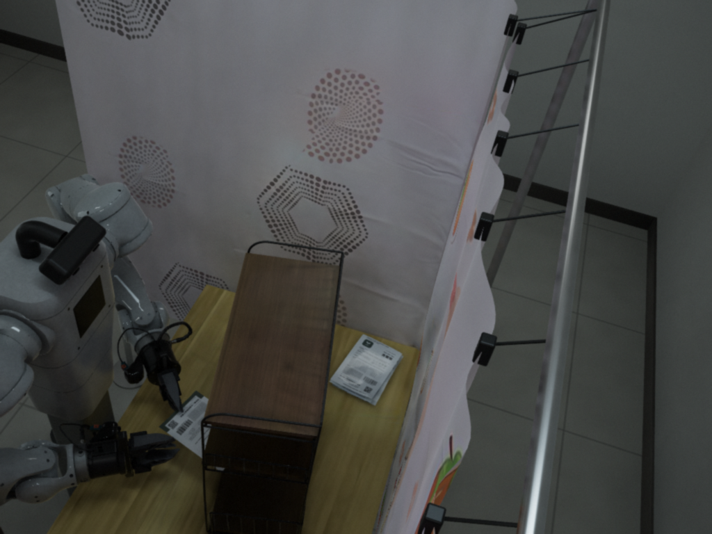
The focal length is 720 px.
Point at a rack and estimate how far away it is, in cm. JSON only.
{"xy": [271, 475], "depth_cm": 153.9}
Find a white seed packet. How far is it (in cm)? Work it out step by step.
Pixel: (364, 367)
Edge pixels: (348, 354), (385, 379)
Apparent size = √((385 - 348)² + (379 - 354)²) = 45 px
Real size ≈ 11.2 cm
Distance from the camera = focal length × real size / apparent size = 720 × 11.2 / 45 = 179.2 cm
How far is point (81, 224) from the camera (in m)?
1.189
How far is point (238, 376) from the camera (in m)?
1.211
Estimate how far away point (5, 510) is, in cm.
216.9
